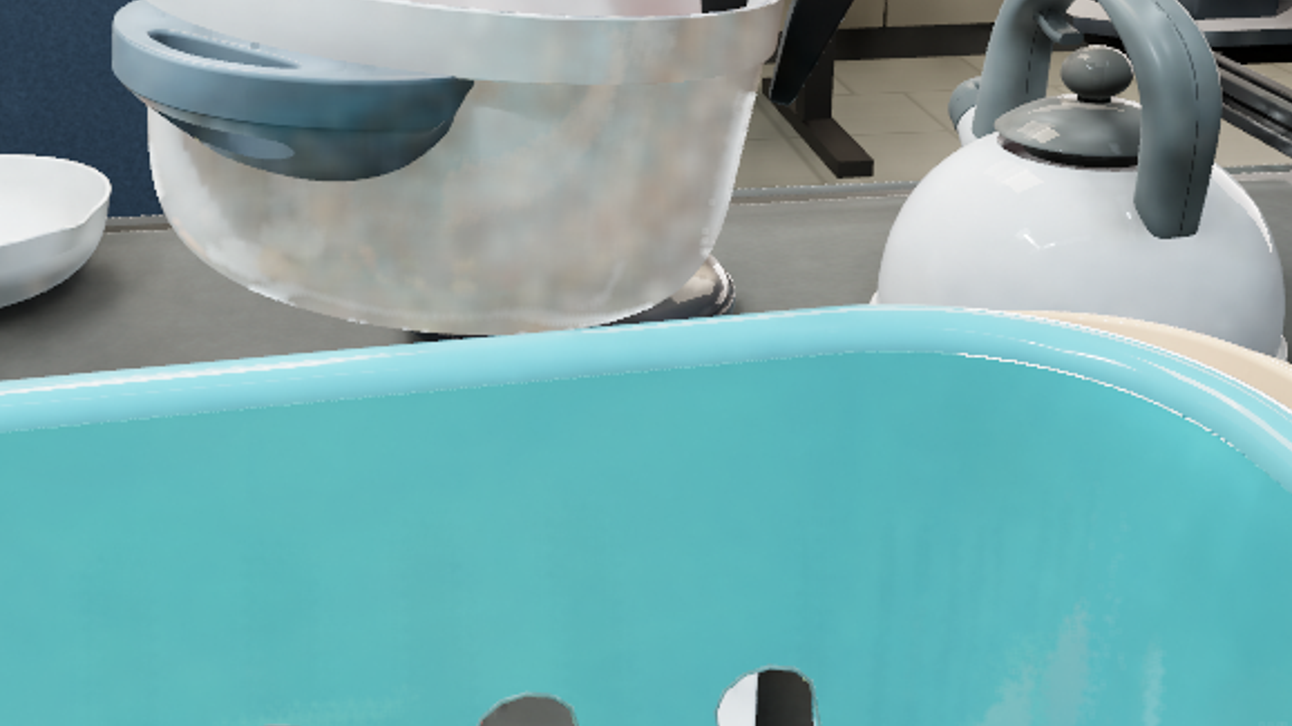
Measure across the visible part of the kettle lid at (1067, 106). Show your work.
Actual size: about 3.4 cm
Edges: (1067, 55), (1067, 165)
Size in the image = 165 - 55 = 110 px
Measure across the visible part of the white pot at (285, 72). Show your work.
Actual size: about 10.5 cm
Edges: (111, 68), (739, 158)
Size in the image = sqrt((739 - 111)^2 + (158 - 68)^2) = 634 px
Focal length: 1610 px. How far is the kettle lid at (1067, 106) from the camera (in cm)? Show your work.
Distance from the camera = focal length * actual size / size in the image = 1610 * 3.4 / 110 = 49.8 cm
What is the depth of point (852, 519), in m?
0.214
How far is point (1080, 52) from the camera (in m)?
0.487
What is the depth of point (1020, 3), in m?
0.508
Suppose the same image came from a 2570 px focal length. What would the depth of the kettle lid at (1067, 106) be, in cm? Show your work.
Distance from the camera = focal length * actual size / size in the image = 2570 * 3.4 / 110 = 79.4 cm
